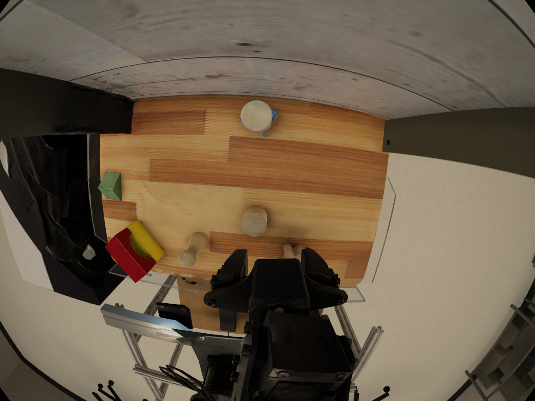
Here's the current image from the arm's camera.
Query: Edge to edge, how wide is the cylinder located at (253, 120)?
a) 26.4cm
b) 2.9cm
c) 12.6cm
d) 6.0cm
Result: b) 2.9cm
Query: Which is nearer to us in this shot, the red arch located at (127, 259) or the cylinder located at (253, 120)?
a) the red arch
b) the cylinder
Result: b) the cylinder
